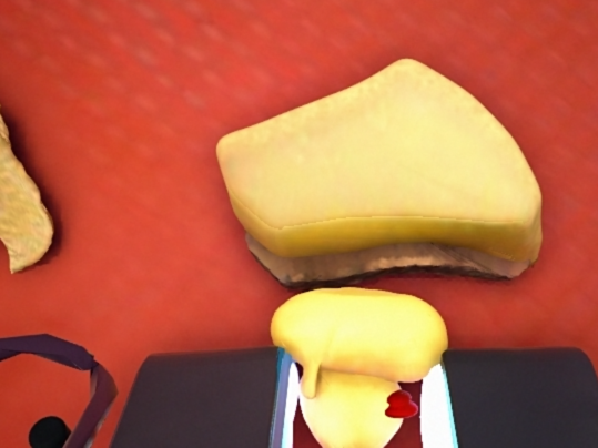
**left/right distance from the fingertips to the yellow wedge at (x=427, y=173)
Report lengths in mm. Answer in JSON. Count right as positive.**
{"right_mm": 13}

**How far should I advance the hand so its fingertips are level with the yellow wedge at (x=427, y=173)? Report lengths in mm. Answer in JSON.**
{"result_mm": 15}

